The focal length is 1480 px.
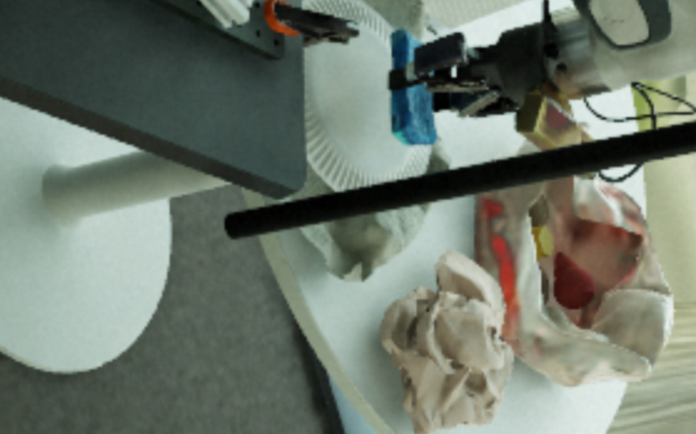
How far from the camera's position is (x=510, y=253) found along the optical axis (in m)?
1.73

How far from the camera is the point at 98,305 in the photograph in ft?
7.48

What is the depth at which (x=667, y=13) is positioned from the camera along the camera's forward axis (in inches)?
51.10

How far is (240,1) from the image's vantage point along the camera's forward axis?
1.22 m

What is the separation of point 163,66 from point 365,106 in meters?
0.39

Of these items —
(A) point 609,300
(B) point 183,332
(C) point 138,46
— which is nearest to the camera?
(C) point 138,46

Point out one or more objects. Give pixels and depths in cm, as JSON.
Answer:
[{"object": "crumpled pale cloth", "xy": [427, 332], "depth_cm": 151.1}]

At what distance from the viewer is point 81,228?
225.8 cm

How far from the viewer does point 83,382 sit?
2.25m

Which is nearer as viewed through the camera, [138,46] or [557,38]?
[138,46]

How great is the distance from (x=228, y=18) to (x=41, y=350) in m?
1.07

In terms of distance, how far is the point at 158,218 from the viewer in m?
2.44

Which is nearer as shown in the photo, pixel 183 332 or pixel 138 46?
pixel 138 46

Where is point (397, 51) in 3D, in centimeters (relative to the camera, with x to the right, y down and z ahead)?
(5.1, -16.7, 150.7)

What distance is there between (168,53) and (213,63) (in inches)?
2.18

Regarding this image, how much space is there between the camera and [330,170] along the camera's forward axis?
147.0 cm

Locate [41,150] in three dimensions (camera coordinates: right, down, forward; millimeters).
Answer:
(-450, -96, 2227)

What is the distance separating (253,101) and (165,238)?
3.997 feet
